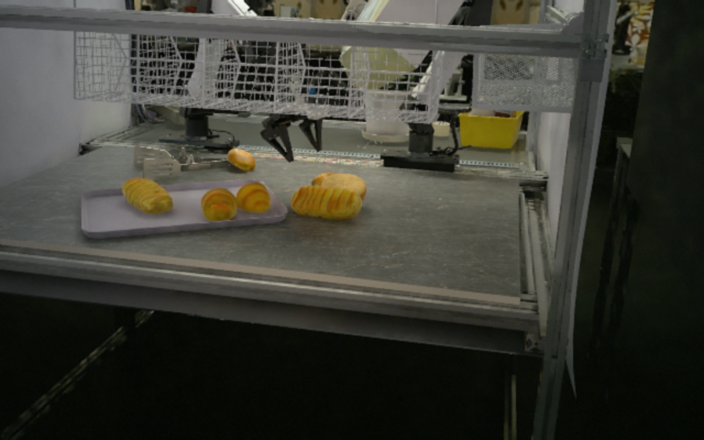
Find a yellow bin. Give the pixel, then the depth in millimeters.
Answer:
[508, 133], 1964 millimeters

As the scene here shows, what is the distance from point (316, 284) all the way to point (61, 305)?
190.4cm

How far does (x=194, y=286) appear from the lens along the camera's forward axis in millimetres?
1136

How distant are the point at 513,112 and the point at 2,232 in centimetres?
136.4

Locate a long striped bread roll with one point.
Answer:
[145, 199]

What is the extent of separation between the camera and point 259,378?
222.2 cm

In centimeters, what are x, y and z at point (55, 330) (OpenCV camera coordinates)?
(-105.5, 39.3, 248.6)

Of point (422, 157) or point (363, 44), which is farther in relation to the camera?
point (422, 157)

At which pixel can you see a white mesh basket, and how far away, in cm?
(563,109), 95.7 cm

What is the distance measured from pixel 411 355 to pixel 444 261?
126.7cm

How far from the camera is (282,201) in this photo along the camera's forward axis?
146.9 cm

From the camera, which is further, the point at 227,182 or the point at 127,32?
the point at 227,182

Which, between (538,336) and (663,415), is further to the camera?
(663,415)

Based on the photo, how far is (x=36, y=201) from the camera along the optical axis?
142.8cm

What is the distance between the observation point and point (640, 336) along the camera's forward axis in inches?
101.10

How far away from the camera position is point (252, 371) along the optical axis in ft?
7.428

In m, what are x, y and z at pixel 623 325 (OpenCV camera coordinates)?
(1.028, 0.398, 2.648)

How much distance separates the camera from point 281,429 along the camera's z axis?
1975mm

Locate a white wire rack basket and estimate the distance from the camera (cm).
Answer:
(439,59), 104.0 cm

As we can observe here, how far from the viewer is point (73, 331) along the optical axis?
8.144 ft

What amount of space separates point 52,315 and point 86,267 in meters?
1.602
